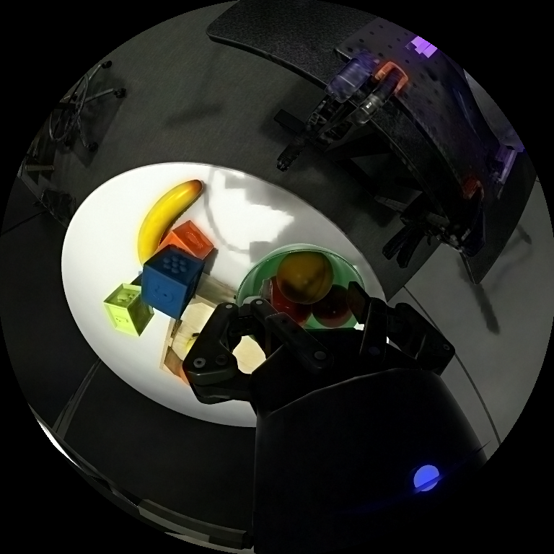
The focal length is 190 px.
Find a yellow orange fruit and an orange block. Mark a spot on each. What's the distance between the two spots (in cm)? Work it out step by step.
Yellow orange fruit: at (299, 267), depth ≈ 17.6 cm
Orange block: at (185, 231), depth ≈ 22.6 cm
Offset across the image ≈ 14.9 cm
Depth offset = 22.6 - 17.6 = 5.0 cm
Total distance = sqrt(offset across the image^2 + depth offset^2) = sqrt(14.9^2 + 5.0^2) = 15.7 cm
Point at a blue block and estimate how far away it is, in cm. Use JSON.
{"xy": [166, 278], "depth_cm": 16.7}
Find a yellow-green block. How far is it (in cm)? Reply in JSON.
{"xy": [120, 304], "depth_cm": 20.1}
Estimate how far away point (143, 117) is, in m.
0.63
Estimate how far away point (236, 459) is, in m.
0.71
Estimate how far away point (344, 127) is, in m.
0.17
